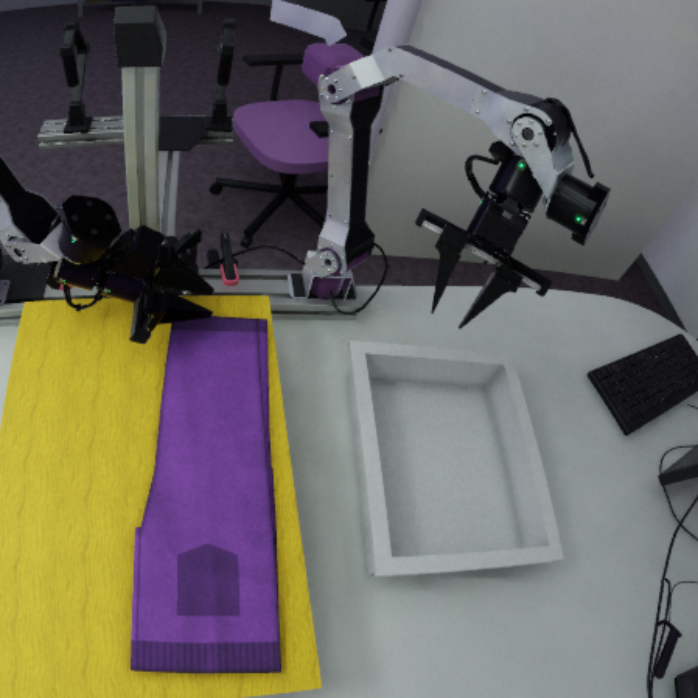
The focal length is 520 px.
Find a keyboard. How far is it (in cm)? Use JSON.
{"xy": [650, 372], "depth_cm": 95.2}
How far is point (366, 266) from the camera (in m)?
2.035
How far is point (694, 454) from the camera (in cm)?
77.5
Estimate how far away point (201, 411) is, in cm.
62.2
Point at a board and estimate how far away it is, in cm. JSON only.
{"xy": [59, 552], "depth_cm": 51.5}
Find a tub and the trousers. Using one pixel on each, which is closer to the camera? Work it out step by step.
Tub: at (462, 409), depth ≈ 82.5 cm
Trousers: at (215, 439), depth ≈ 60.7 cm
Comparison: 60.7 < 82.5
Closer to the camera: trousers
